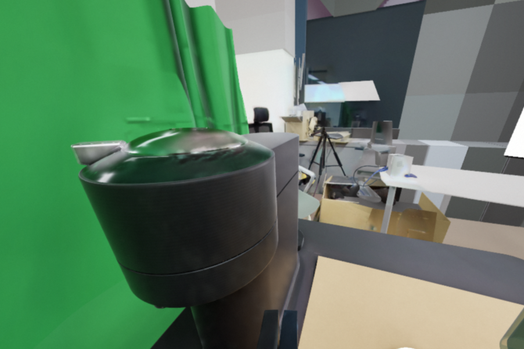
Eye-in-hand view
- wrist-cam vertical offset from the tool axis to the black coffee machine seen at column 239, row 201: 63 mm up.
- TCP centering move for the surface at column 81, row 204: 292 mm left, 56 mm up.
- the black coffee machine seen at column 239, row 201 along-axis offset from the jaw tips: 22 mm.
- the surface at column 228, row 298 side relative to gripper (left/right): Left.
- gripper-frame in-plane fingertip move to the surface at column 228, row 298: 55 mm left, 35 mm down.
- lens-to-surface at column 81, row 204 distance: 256 mm.
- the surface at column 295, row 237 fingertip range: 263 mm.
